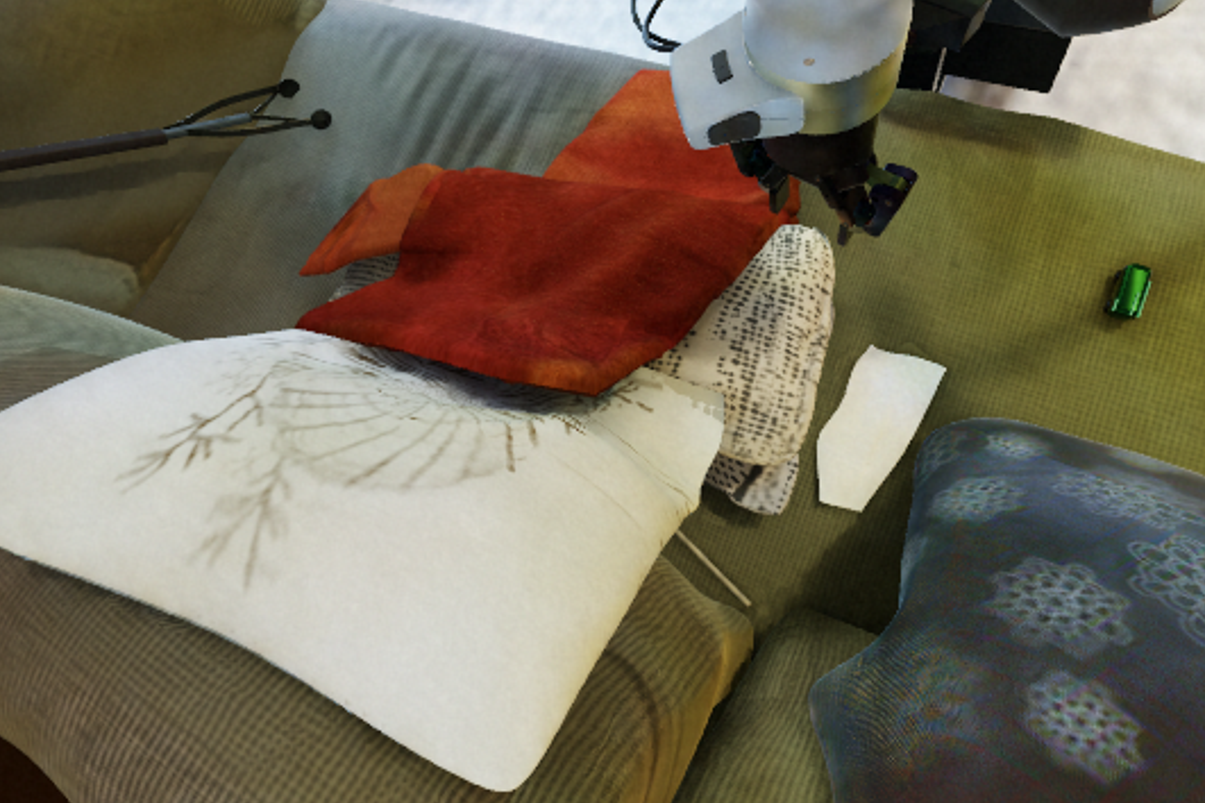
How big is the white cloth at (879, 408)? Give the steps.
Actual size ≈ 18.2 cm
Opposite edges: (830, 504), (907, 356)
Apparent size = √((907 - 830)² + (504 - 356)²) = 167 px
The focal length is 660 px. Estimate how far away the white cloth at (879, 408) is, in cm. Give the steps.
Depth = focal length · actual size / apparent size = 660 · 18.2 / 167 = 71.9 cm
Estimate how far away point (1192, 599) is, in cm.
40.1
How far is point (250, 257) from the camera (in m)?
1.005
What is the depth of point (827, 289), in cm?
67.2
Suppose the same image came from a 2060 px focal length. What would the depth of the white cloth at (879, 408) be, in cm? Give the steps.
Depth = focal length · actual size / apparent size = 2060 · 18.2 / 167 = 224.5 cm
